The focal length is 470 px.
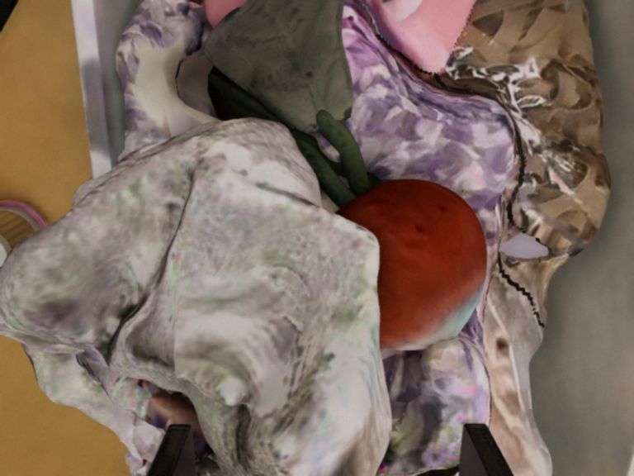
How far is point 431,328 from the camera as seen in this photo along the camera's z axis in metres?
0.198

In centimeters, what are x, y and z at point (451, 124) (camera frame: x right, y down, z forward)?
(6.4, -5.4, 22.4)

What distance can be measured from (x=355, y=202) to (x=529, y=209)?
0.125m

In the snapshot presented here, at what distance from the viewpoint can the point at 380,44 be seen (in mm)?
235

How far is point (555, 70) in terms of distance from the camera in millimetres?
267

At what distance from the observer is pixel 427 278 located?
0.190m

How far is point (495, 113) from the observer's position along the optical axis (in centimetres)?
22.9

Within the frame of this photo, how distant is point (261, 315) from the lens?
6.85 inches

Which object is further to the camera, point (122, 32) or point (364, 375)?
point (122, 32)

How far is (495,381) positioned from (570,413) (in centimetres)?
8.1

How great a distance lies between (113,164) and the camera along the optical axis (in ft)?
0.640

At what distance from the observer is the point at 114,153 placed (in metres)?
0.196

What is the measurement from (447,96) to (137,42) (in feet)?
0.493

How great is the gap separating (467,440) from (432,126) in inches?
5.37

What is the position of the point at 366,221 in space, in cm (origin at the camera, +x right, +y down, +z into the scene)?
(2.1, -0.7, 19.7)

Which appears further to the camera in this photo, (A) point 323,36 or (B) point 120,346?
(A) point 323,36

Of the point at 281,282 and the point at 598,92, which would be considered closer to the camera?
the point at 281,282
